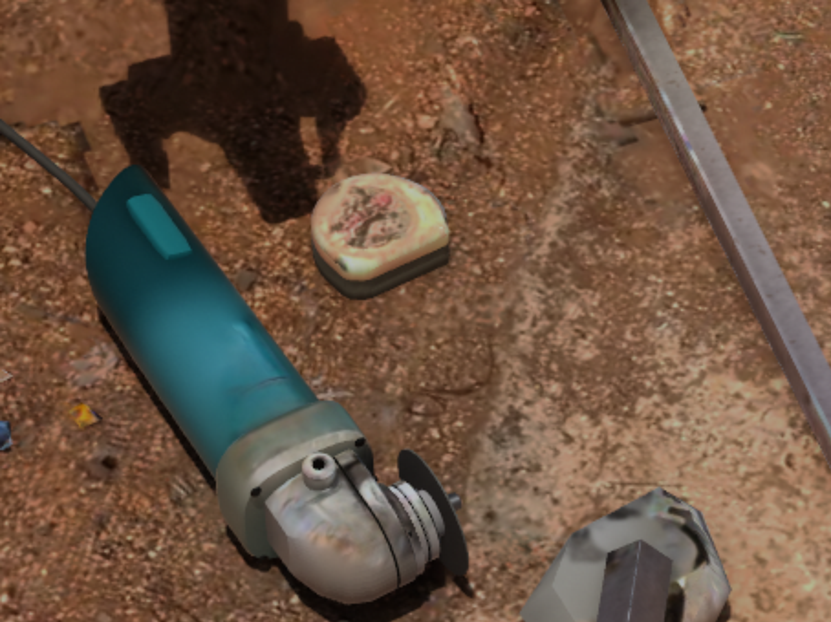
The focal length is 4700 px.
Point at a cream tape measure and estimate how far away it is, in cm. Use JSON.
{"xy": [366, 233], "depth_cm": 252.6}
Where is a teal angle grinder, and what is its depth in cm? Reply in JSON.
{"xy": [315, 493], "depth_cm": 238.2}
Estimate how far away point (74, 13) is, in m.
2.65
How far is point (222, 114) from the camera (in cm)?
260.8
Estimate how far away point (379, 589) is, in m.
2.38
